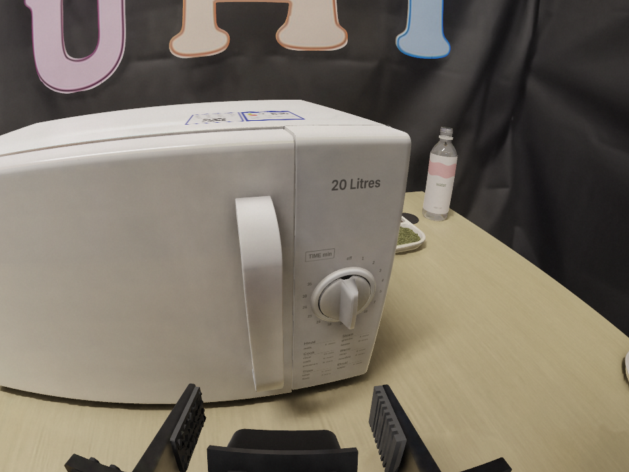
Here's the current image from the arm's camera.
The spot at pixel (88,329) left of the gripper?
Yes.
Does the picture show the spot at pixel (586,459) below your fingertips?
Yes.
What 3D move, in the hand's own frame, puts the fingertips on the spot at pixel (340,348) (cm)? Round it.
Right: 4 cm, down: 4 cm, forward: 12 cm.
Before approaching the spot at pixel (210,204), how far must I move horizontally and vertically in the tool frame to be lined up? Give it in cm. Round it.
Left: 4 cm, up: 9 cm.
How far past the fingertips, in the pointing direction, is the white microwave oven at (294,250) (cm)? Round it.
About 8 cm.
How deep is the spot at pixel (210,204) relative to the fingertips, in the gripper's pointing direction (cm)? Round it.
About 5 cm.
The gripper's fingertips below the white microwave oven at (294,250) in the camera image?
Yes.
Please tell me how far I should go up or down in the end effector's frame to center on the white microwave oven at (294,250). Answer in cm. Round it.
Up: 6 cm.
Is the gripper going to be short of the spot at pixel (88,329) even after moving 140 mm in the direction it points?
No.
